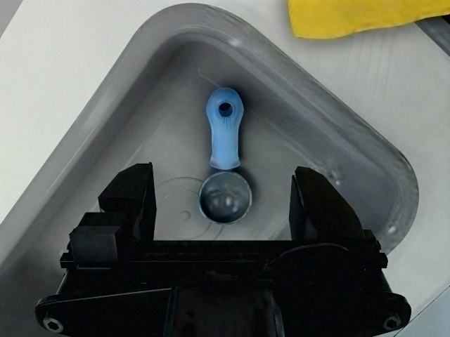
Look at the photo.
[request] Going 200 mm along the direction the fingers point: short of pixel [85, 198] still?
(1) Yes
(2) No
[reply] 2
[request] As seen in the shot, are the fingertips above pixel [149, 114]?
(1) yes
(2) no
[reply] 2
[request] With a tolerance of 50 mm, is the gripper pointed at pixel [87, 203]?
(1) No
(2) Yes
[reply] 1
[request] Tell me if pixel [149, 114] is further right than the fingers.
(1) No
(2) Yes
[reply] 1
